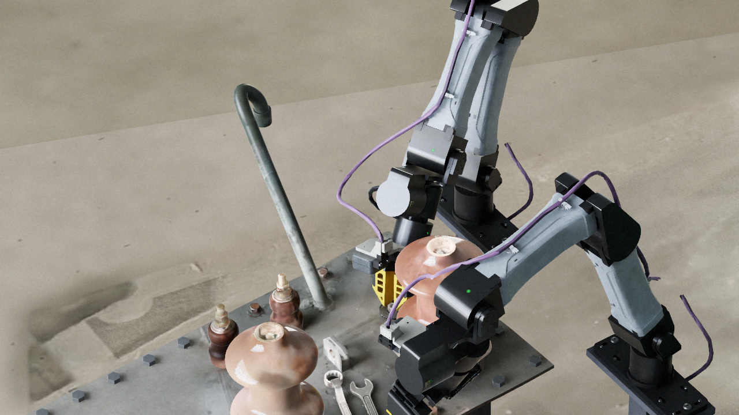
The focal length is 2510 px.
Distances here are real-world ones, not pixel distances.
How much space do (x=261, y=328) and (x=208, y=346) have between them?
34.6 cm

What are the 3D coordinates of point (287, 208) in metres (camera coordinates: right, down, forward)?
(-0.127, 0.002, 3.871)

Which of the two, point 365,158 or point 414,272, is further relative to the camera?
point 365,158

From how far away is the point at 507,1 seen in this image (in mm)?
3825

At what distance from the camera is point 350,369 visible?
148.89 inches

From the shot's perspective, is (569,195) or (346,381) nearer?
(569,195)

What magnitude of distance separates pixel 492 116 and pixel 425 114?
0.488 feet

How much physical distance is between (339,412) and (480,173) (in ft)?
1.549

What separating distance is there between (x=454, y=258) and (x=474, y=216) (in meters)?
0.393

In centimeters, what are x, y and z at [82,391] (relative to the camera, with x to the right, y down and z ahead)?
(-42.9, 27.5, 376.2)

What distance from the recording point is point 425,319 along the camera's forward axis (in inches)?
144.93

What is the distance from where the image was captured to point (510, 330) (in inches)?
151.19

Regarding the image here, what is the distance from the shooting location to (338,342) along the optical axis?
3778 millimetres

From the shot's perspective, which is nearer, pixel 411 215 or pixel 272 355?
pixel 272 355

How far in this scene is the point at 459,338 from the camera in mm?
3319

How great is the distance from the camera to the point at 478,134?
3.913 metres

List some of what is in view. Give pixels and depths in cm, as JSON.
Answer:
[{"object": "small brown bushing", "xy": [290, 301], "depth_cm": 380.8}, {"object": "silver open end wrench", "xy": [359, 391], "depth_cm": 373.7}, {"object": "grey metal lug", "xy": [342, 353], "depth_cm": 376.2}, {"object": "large tan ceramic bushing", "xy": [287, 355], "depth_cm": 348.0}, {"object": "silver ring spanner", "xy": [335, 383], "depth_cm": 373.4}, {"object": "long grey pipe", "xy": [260, 120], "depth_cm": 389.0}]

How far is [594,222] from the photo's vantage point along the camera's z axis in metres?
3.388
